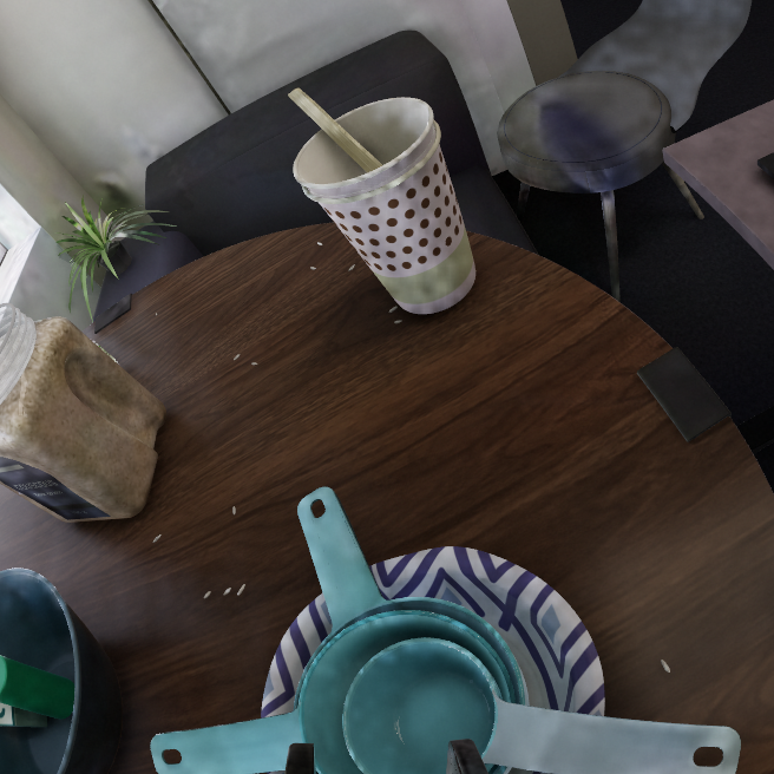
The depth of the patterned cup at (421, 271) is 0.353 m.
The lateral shift required before the jaws line up with the teal utensil at (412, 723) is 0.019 m to the right.
The left/right displacement of point (171, 578) relative to the tool tip is 0.117 m to the left.
The gap from the gripper tips to the paper cup at (405, 129) is around 0.335 m.
